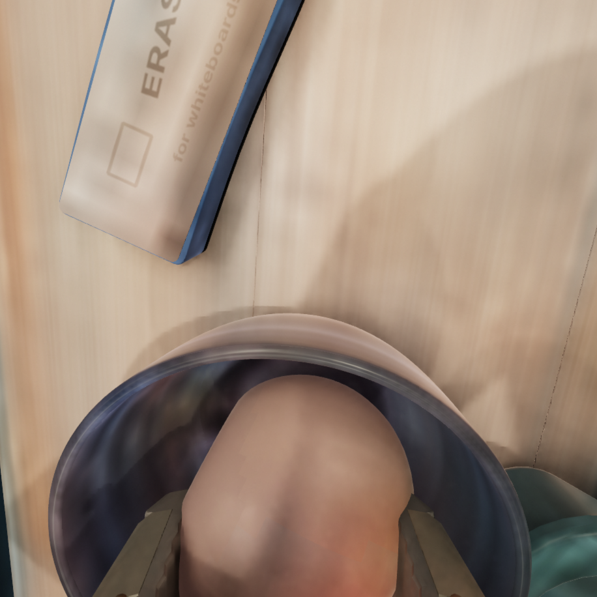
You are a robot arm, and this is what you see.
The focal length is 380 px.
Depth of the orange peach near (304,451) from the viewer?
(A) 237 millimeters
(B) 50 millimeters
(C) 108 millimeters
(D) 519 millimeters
C

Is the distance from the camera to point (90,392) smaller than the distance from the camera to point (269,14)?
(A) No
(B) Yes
A

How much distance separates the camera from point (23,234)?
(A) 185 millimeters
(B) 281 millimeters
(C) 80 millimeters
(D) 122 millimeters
A

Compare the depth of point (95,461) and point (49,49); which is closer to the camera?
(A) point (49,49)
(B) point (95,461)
B

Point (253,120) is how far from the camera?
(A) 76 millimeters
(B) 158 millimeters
B

